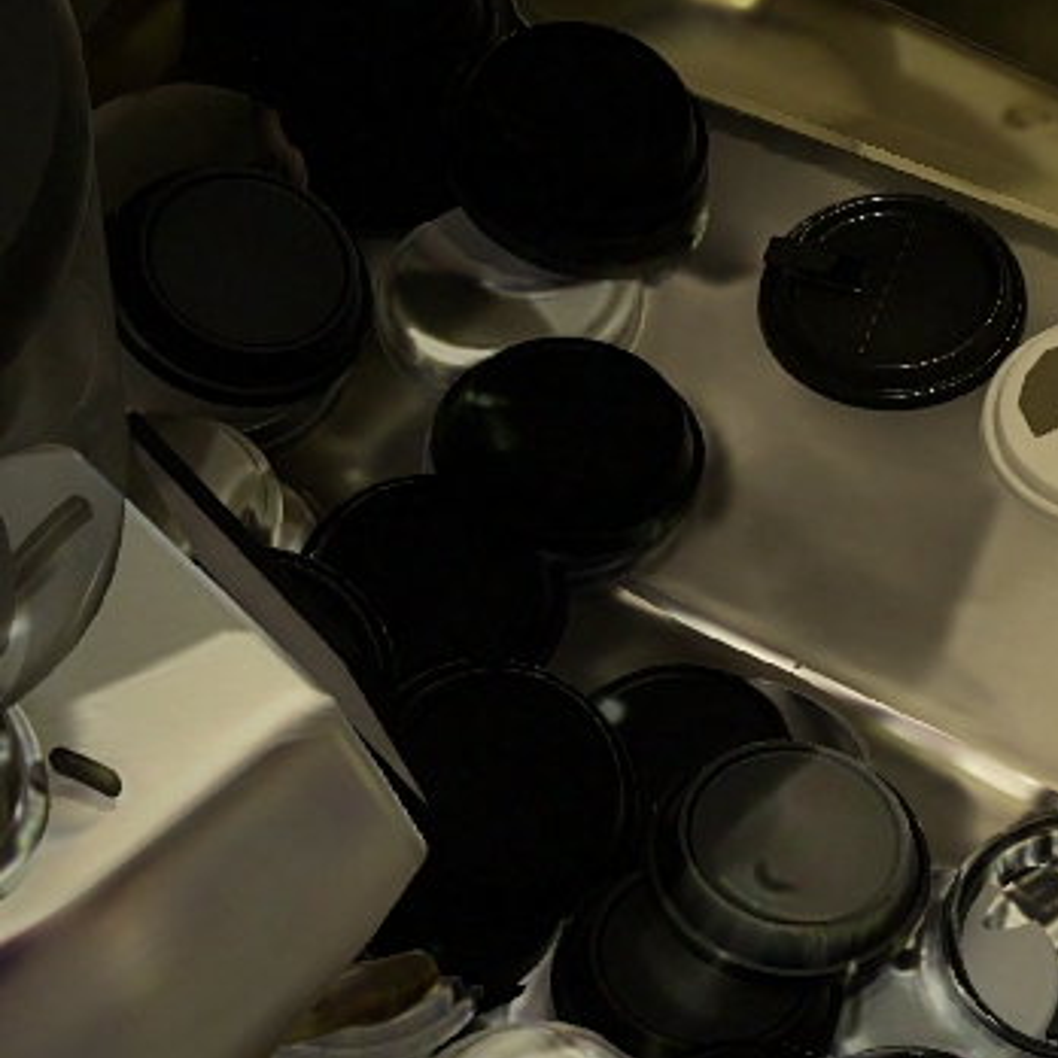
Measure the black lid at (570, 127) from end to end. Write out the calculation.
Physical size ≈ 9.1 cm
Edges: (441, 127), (708, 127)
Size in the image = 708 - 441 = 267 px
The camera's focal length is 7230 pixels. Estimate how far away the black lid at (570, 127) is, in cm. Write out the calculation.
Distance = focal length × physical size / size in the image = 7230 × 9.1 / 267 = 246.4 cm
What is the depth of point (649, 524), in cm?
233.6
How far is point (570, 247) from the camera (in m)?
2.400
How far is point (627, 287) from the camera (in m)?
2.418
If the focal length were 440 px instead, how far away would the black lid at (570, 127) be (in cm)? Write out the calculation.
Distance = focal length × physical size / size in the image = 440 × 9.1 / 267 = 15.0 cm
